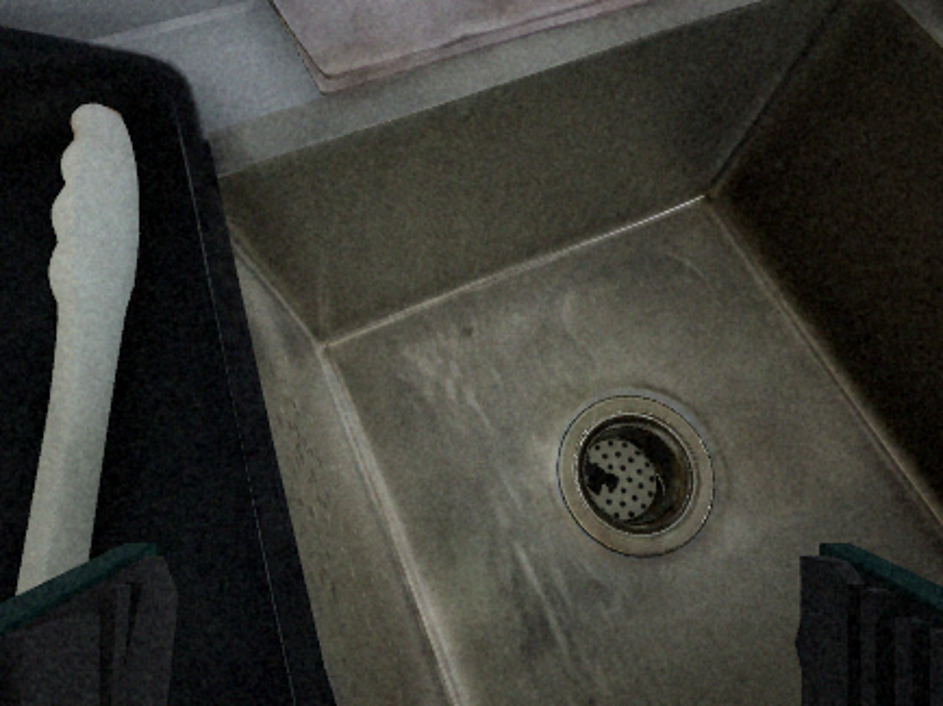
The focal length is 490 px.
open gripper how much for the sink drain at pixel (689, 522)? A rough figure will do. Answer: roughly 4 inches
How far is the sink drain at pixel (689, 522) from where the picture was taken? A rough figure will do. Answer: roughly 13 inches
